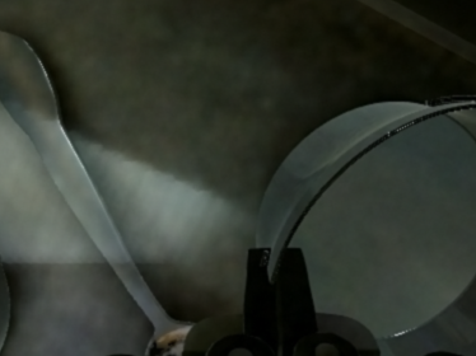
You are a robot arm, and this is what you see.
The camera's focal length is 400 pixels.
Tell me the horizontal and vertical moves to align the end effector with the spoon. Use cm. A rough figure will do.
Left 8 cm, up 6 cm
